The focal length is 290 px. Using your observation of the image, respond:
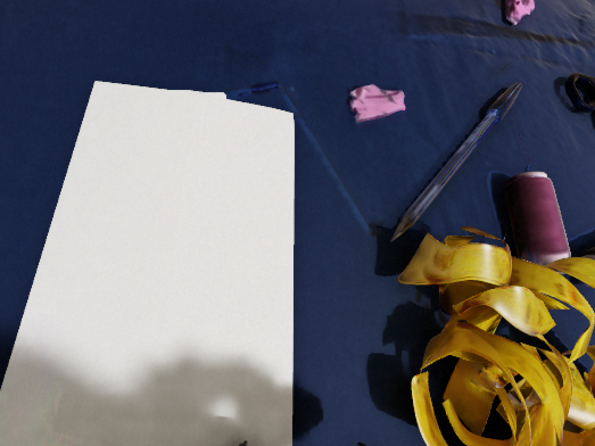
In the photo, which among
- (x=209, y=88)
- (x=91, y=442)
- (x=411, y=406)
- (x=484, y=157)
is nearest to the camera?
(x=91, y=442)

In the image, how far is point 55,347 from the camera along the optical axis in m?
0.112

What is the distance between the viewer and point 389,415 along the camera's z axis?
0.129 m

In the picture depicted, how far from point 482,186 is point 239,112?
15.4 cm

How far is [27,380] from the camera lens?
108 millimetres

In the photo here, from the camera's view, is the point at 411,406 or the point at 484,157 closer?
the point at 411,406

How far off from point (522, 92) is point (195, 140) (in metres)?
0.240

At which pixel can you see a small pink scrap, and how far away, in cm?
[369,102], 17.9 cm

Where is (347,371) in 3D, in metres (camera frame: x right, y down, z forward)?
(0.023, 0.066, 0.132)

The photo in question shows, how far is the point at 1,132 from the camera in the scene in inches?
5.30

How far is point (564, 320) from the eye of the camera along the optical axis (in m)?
0.160

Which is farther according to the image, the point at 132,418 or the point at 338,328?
the point at 338,328

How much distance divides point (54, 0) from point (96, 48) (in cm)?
4.0

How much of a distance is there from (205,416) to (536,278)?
0.474 feet

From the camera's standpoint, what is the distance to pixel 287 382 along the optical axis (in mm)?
122

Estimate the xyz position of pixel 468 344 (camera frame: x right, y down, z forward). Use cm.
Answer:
(6.5, 4.5, 11.0)

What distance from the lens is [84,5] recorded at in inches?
6.43

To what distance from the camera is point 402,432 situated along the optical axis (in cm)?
12.8

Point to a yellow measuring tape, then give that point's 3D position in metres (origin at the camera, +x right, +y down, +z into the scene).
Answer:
(465, 281), at (0.083, 0.028, 0.142)

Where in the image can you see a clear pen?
[415,207]
